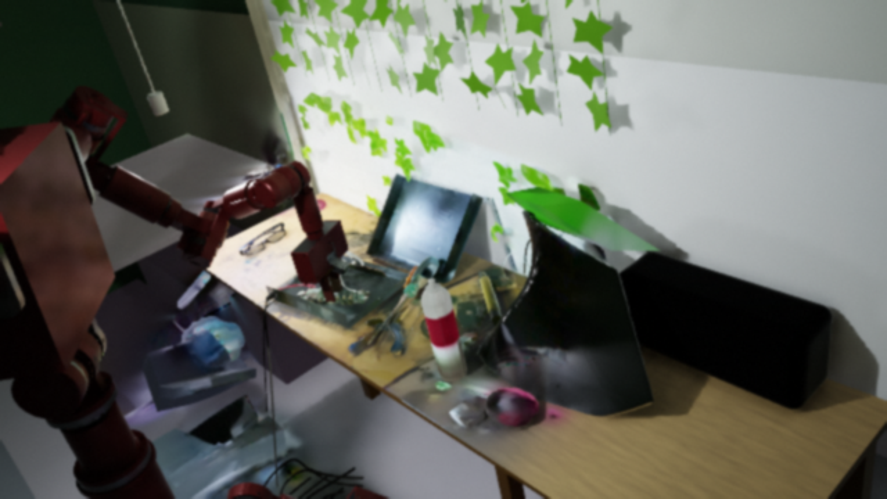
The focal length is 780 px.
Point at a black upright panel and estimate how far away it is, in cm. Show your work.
Position in the image: (570, 331)
Endpoints: (514, 299), (813, 394)
Span in pixels = √((813 − 514)² + (394 − 299)²) = 314 px
Physical span ≈ 50.2 cm
Distance from the camera = focal length × physical span / span in pixels = 780 × 50.2 / 314 = 124.7 cm
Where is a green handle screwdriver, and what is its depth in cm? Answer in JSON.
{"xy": [428, 270], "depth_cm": 169.2}
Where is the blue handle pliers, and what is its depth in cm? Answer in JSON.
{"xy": [394, 329], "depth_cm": 158.5}
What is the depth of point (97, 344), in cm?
136.8
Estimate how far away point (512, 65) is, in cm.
140.0
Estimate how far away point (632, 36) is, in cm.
123.3
